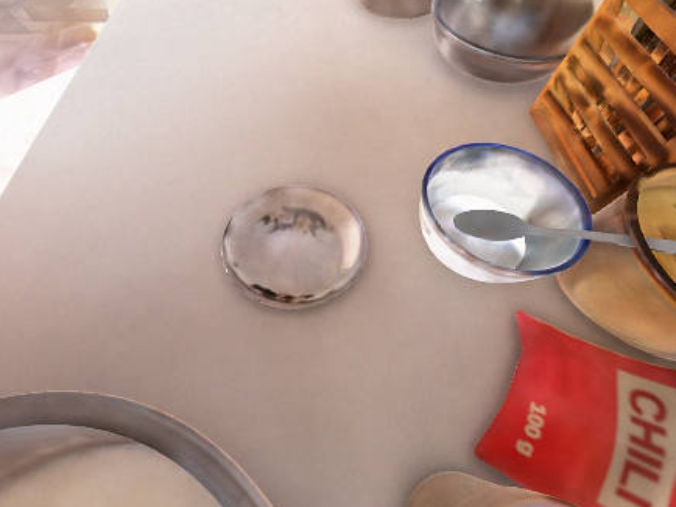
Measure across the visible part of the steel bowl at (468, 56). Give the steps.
Physical span ≈ 12.6 cm
Edge pixels: (434, 38), (543, 78)
Span in the image = √((543 − 434)² + (78 − 38)²) = 116 px
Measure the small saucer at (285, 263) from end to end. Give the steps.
Physical span ≈ 10.9 cm
Edge pixels: (221, 246), (365, 246)
Span in the image = 365 − 221 = 144 px
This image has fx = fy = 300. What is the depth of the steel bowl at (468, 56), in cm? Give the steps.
Depth = focal length × physical span / span in the image = 300 × 12.6 / 116 = 32.6 cm
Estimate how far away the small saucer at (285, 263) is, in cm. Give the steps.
Depth = focal length × physical span / span in the image = 300 × 10.9 / 144 = 22.7 cm
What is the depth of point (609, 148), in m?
0.23
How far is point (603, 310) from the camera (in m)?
0.20
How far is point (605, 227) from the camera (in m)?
0.18
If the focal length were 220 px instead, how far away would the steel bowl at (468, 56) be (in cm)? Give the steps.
Depth = focal length × physical span / span in the image = 220 × 12.6 / 116 = 23.9 cm
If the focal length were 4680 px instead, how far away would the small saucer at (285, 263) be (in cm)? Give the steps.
Depth = focal length × physical span / span in the image = 4680 × 10.9 / 144 = 354.2 cm
